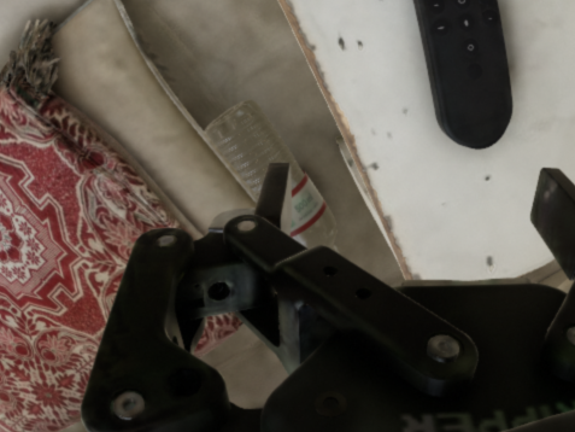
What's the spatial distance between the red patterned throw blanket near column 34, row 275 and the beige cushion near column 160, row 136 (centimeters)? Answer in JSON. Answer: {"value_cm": 18.7}
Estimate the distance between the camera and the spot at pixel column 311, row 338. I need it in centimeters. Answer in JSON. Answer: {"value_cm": 10.0}
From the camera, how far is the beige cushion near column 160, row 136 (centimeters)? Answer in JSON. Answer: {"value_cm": 42.0}
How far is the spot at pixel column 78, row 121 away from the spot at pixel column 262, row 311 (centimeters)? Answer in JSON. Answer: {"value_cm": 34.1}
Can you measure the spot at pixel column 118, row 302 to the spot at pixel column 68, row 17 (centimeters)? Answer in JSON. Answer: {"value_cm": 41.8}
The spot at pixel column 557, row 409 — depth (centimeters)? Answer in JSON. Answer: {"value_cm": 6.4}
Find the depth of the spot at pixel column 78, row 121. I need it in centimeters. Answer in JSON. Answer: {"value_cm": 38.8}
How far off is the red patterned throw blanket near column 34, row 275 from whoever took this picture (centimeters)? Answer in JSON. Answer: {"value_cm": 42.0}
